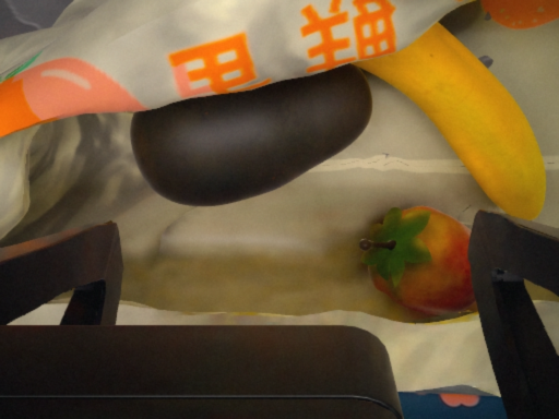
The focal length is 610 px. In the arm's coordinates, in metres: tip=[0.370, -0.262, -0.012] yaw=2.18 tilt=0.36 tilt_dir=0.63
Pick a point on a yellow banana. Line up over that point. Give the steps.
Yellow banana: pixel (480, 97)
Where the gripper would land: (292, 41)
Error right in the image: about 0.069 m
Error up in the image: about -0.026 m
Image right, in the arm's axes = (cos(yaw), sin(yaw)) = (cos(2.18), sin(2.18)) = (-0.572, 0.820)
Image up, in the arm's axes = (-sin(yaw), cos(yaw)) = (-0.820, -0.572)
Move = error right * image right + error up * image up = 0.069 * (-0.572, 0.820) + (-0.026) * (-0.820, -0.572) = (-0.018, 0.071) m
New position = tip + move = (0.370, -0.262) + (-0.018, 0.071) = (0.352, -0.191) m
Distance to move = sqrt((-0.018)^2 + 0.071^2) = 0.073 m
Lined up to begin with (within 0.02 m)? 0.073 >= 0.02, so no
